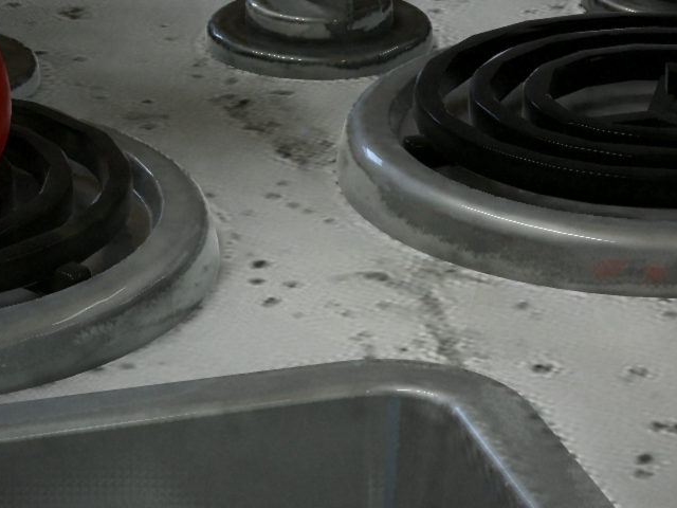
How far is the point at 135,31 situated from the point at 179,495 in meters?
0.217

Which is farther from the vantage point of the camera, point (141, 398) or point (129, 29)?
point (129, 29)

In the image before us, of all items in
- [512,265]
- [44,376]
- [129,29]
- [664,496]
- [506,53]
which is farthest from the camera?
[129,29]

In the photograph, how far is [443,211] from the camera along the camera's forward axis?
64.0 centimetres

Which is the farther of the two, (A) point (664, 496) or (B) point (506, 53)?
(B) point (506, 53)

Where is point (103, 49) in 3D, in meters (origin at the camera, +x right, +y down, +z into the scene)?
(-0.055, -0.048, 0.758)

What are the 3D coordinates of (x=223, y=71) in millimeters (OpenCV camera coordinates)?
(-27, -42, 744)

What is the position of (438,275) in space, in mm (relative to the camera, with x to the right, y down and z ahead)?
(20, 4, 634)

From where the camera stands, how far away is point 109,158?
0.641m

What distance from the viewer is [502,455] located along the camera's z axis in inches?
21.88

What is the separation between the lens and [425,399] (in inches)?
22.82

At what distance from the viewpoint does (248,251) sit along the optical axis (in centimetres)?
64.5

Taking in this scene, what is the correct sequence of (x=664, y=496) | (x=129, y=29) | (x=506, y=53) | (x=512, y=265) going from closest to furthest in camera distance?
(x=664, y=496)
(x=512, y=265)
(x=506, y=53)
(x=129, y=29)

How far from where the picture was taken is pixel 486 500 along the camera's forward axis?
21.97 inches

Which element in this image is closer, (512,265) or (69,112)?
(512,265)

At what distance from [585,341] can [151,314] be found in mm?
82

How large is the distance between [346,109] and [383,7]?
4.1 centimetres

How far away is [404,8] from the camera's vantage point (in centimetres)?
76.9

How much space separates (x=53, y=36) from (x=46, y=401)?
20.5 centimetres

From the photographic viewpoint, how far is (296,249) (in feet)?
2.121

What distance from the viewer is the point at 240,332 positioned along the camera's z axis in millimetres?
609

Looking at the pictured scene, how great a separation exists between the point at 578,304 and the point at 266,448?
7.7 cm

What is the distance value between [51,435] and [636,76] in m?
0.193
